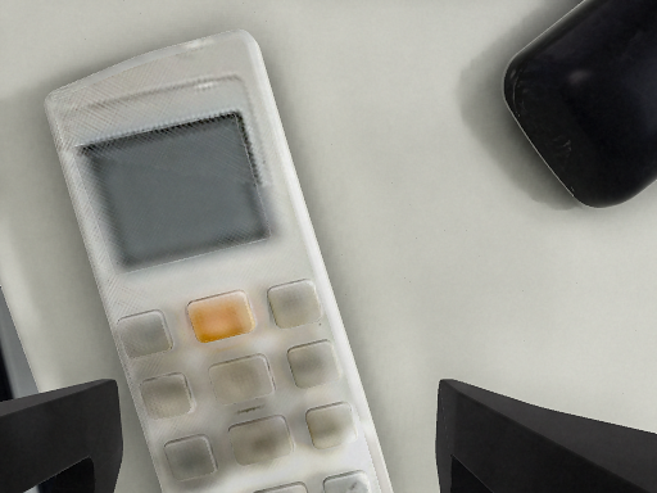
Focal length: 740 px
Depth estimate for the white air conditioner remote @ column 231, row 284, please. (in inches)
=> 5.5 in
Estimate how far from the lens pixel column 597, row 8 is. (in inches)
=> 5.6 in
is pixel column 480, row 453 closer than 5.2 in to the camera
(Y/N)
=> Y
Looking at this photo, is pixel column 113, row 392 farther from the camera than pixel column 227, row 325? (Y/N)
=> N
How far away does pixel column 221, row 267 sit from the point where this was shot? (in inches)
=> 5.5 in
How far back from the lens is pixel column 81, row 144? (in inches)
=> 5.3 in
Report the depth value at pixel column 114, row 247. (in inches)
=> 5.5 in
